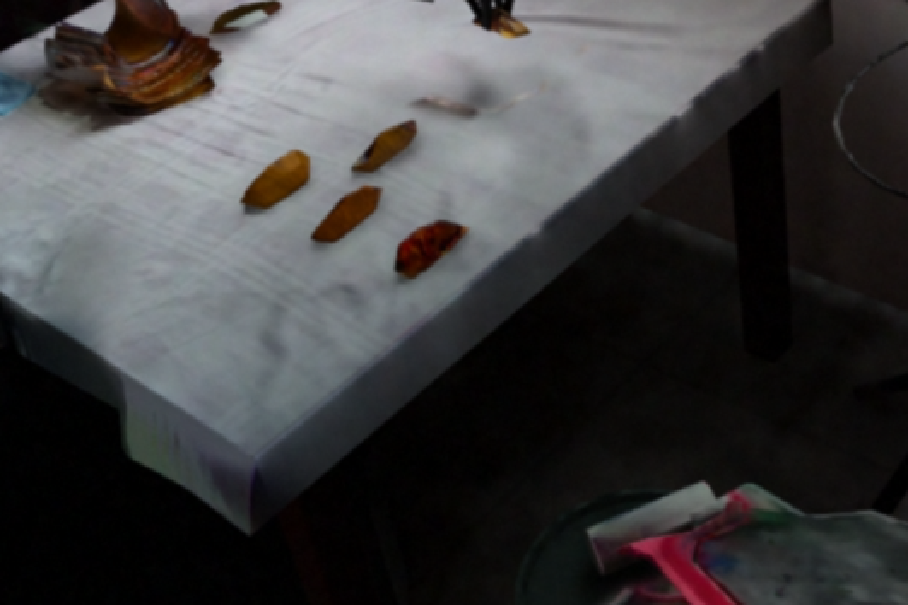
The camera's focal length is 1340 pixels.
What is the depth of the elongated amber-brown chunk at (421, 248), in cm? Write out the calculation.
Physical size ≈ 7.1 cm
Endpoints: (397, 271), (452, 222)
Apparent size = √((452 − 397)² + (271 − 222)²) = 74 px
Distance = focal length × physical size / apparent size = 1340 × 7.1 / 74 = 128.6 cm
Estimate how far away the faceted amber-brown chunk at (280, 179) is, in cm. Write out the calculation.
Physical size ≈ 8.3 cm
Endpoints: (247, 205), (309, 158)
Apparent size = √((309 − 247)² + (205 − 158)²) = 78 px
Distance = focal length × physical size / apparent size = 1340 × 8.3 / 78 = 142.6 cm
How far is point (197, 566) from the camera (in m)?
1.34
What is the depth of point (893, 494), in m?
1.50
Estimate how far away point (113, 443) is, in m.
1.52
